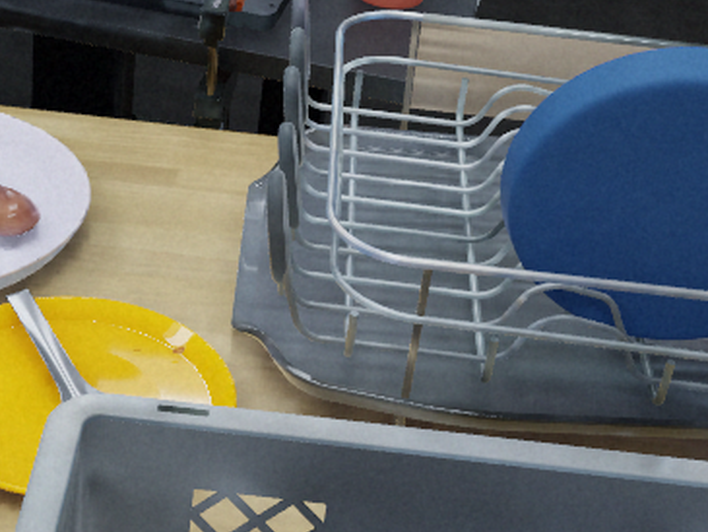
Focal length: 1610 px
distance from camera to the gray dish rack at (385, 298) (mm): 960
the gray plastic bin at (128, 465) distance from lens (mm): 691
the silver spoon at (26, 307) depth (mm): 903
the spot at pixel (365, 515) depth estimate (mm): 704
